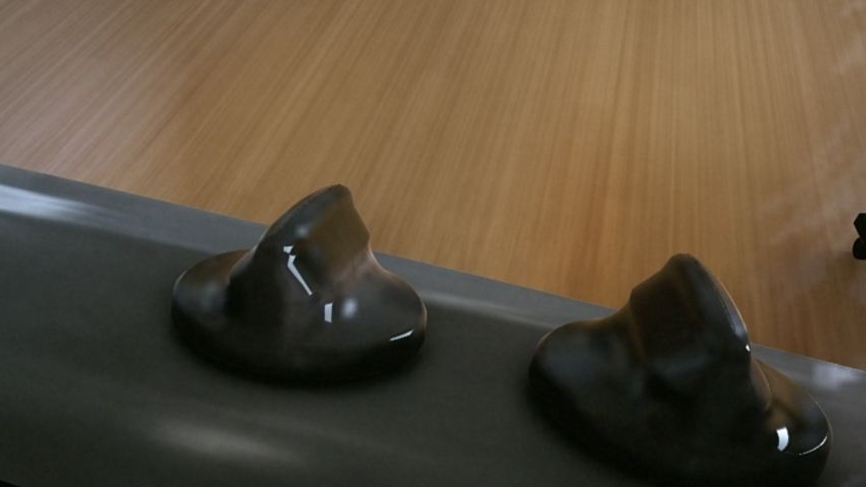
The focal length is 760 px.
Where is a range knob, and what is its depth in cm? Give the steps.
Position in the image: (666, 417)
Edges: (615, 458), (751, 350)
Span in the image = sqrt((751 - 615)^2 + (458 - 350)^2) = 174 px
Real span ≈ 2.7 cm
Depth = focal length * real span / span in the image = 760 * 2.7 / 174 = 11.8 cm
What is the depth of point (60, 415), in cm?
12.4
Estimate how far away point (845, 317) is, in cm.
132.4
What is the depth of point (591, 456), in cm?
12.9
